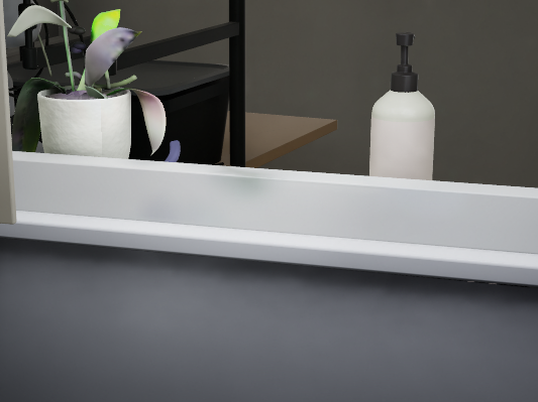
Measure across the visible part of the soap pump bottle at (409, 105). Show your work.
Real size ~ 5.7 cm
Edges: (374, 104), (432, 107)
Size in the image = sqrt((432 - 374)**2 + (107 - 104)**2) = 58 px
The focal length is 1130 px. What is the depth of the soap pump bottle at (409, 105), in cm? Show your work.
Depth = focal length * real size / size in the image = 1130 * 5.7 / 58 = 111.1 cm
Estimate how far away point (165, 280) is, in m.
1.109
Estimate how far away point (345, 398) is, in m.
1.093
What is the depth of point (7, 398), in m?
1.190
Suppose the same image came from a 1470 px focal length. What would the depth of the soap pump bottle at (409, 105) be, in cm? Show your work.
Depth = focal length * real size / size in the image = 1470 * 5.7 / 58 = 144.5 cm
